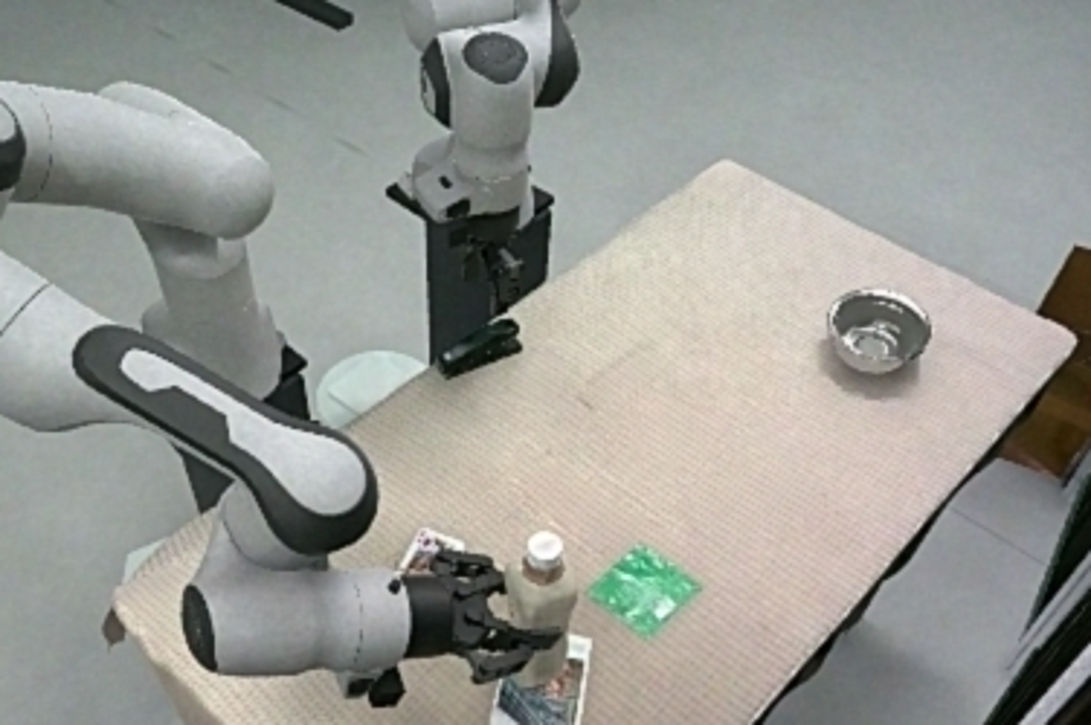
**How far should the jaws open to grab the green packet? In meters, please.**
~0.09 meters

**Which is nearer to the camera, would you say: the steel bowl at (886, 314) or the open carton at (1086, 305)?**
the steel bowl

